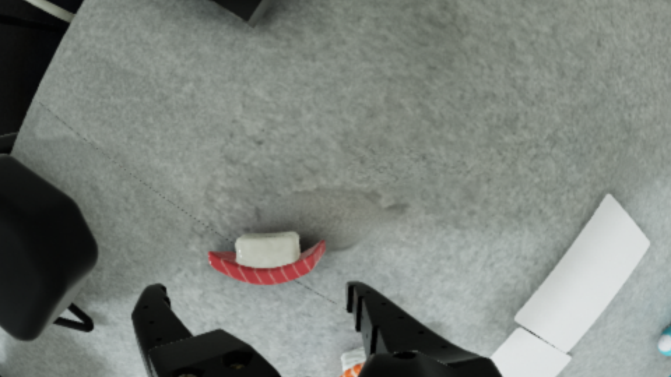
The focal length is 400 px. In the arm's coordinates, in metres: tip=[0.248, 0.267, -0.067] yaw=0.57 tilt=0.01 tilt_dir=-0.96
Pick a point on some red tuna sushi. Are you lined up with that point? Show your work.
Red tuna sushi: at (248, 263)
Spot straight below the gripper: (302, 267)
Error right in the picture ≈ -0.022 m
Error up in the picture ≈ 0.000 m
Picture right, in the arm's axes = (cos(yaw), sin(yaw)) = (cos(0.57), sin(0.57)) = (0.842, 0.540)
Picture up, in the arm's axes = (-sin(yaw), cos(yaw)) = (-0.540, 0.842)
Move = error right * picture right + error up * picture up = -0.022 * (0.842, 0.540) + 0.000 * (-0.540, 0.842) = (-0.019, -0.012) m
Target = tip + move = (0.248, 0.267) + (-0.019, -0.012) = (0.229, 0.255) m
Distance to move = sqrt((-0.019)^2 + (-0.012)^2) = 0.022 m
Lined up (within 0.02 m)? 0.022 >= 0.02, so no
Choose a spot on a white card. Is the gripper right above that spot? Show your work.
White card: at (590, 259)
Spot straight below the gripper: (302, 267)
Error right in the picture ≈ 0.160 m
Error up in the picture ≈ -0.018 m (measured in the arm's xy plane; from this camera angle, the point appears above the landing spot)
Picture right, in the arm's axes = (cos(yaw), sin(yaw)) = (cos(0.57), sin(0.57)) = (0.842, 0.540)
Picture up, in the arm's axes = (-sin(yaw), cos(yaw)) = (-0.540, 0.842)
Move = error right * picture right + error up * picture up = 0.160 * (0.842, 0.540) + (-0.018) * (-0.540, 0.842) = (0.144, 0.071) m
Target = tip + move = (0.248, 0.267) + (0.144, 0.071) = (0.392, 0.338) m
Distance to move = sqrt(0.144^2 + 0.071^2) = 0.161 m
Lined up (within 0.02 m)? 0.161 >= 0.02, so no
